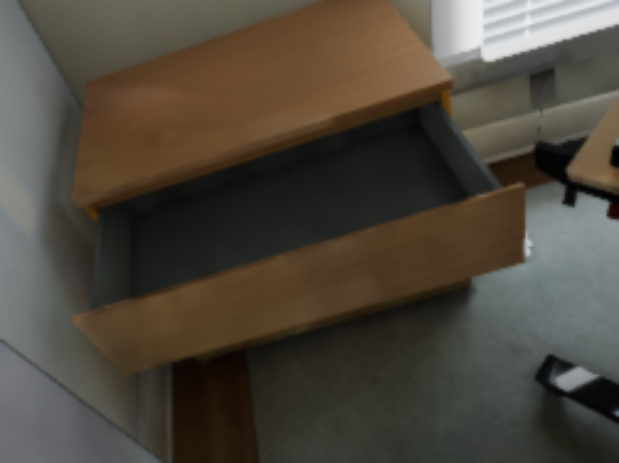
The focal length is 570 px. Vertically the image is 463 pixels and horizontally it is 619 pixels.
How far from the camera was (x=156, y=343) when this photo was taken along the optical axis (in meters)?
1.068

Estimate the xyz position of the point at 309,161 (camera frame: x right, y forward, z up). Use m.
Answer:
(-0.016, 1.365, 0.174)

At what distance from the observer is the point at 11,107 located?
3.680ft

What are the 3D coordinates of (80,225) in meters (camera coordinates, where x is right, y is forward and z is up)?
(-0.587, 1.349, 0.018)

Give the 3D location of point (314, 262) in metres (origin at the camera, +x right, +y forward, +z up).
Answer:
(-0.004, 0.998, -0.049)

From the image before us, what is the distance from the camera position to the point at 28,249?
1069mm

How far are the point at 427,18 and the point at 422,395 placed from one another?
0.989m

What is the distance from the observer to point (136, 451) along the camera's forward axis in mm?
1131

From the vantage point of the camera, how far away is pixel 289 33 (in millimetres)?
1371

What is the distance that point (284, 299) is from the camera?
1.056 metres

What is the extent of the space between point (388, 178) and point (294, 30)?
443mm

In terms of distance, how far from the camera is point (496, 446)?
1431 millimetres

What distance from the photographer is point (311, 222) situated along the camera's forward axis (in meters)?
1.235

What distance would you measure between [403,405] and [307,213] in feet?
1.964

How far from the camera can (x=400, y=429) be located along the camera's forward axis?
149.3 centimetres

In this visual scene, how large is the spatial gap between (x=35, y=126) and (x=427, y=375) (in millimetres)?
1165

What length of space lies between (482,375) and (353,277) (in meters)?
0.656

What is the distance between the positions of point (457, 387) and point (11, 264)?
1.109 meters
